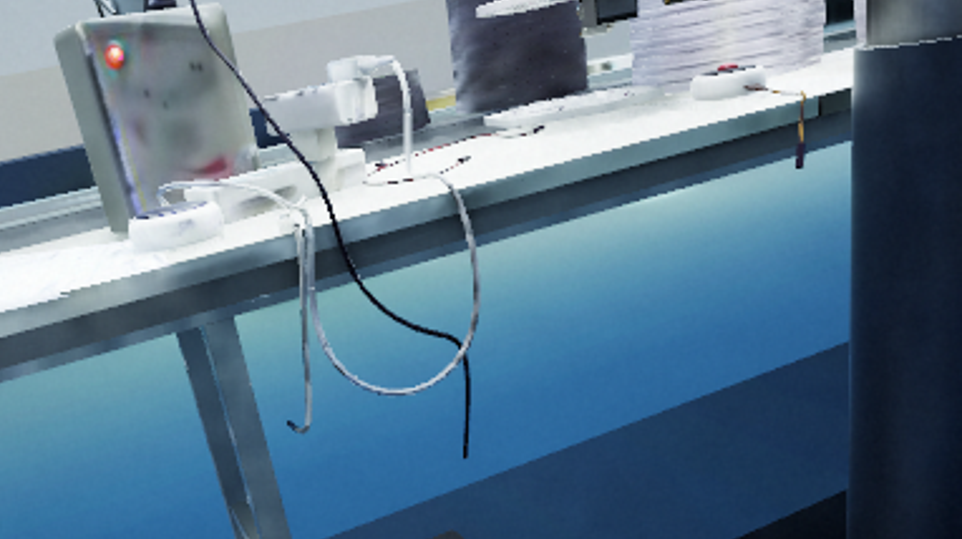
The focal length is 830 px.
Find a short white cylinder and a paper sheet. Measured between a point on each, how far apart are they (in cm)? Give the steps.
Short white cylinder: at (162, 220), depth ~ 73.4 cm
Paper sheet: at (36, 275), depth ~ 74.2 cm
Difference across the image ~ 12.4 cm
Depth difference = 74.2 - 73.4 = 0.8 cm
Straight-line distance = sqrt(difference across the image**2 + depth difference**2) = sqrt(12.4**2 + 0.8**2) = 12.4 cm
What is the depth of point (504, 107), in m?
1.592
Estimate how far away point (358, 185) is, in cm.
93.2
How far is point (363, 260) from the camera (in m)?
0.756
